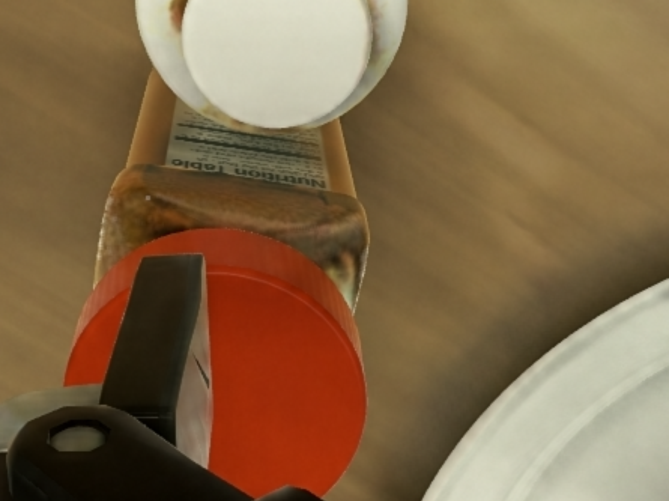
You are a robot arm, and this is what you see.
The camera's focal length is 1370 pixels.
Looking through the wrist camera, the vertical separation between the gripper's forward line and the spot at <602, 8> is 4 millimetres up.
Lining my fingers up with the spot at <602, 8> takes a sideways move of 33 millimetres to the right.
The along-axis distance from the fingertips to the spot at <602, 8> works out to 125 millimetres.
